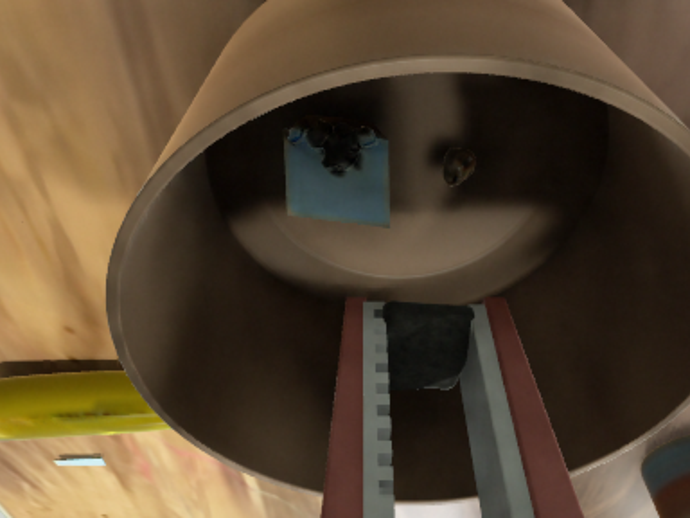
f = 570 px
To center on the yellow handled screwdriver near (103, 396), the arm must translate left.
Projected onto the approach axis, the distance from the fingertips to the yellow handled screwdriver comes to 3 cm.
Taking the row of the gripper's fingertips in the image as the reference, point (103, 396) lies below it.
